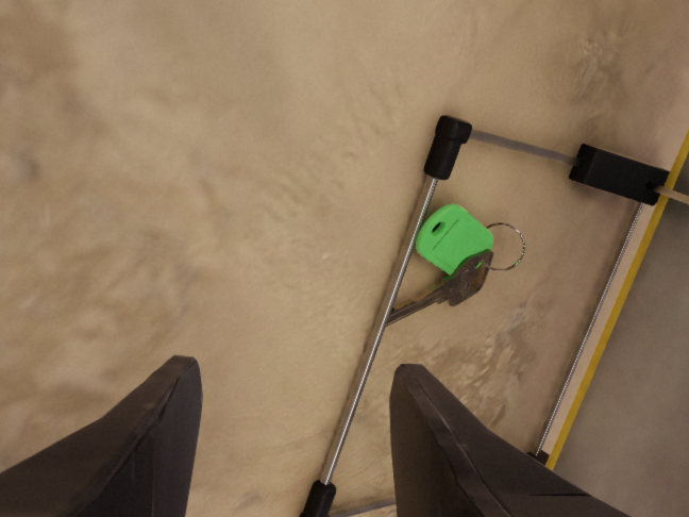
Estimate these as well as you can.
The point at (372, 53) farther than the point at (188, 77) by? 39 mm
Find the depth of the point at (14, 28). 169 mm
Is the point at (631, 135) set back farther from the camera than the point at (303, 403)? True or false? true
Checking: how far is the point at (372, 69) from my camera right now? 243 mm
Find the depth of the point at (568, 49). 306 mm
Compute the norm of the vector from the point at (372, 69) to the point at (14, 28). 106 mm
